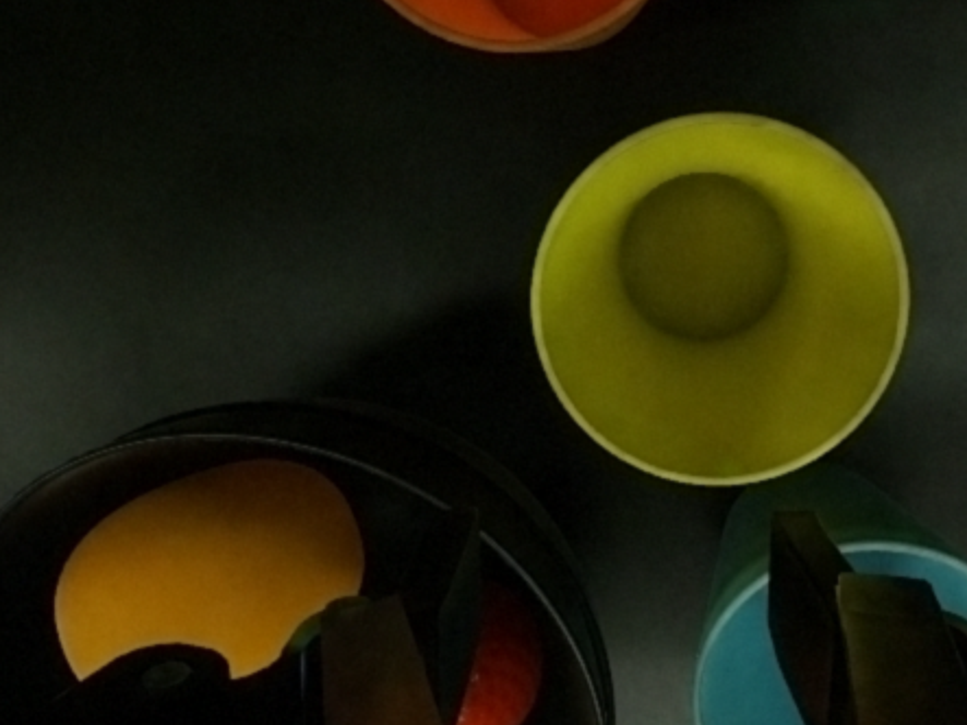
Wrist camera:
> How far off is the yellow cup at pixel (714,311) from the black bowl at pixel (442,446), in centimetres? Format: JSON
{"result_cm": 9.6}
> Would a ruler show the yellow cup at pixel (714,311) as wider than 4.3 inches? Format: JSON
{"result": false}
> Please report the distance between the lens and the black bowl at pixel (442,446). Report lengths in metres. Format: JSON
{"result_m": 0.205}
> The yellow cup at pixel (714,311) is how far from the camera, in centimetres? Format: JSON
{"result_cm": 25.3}
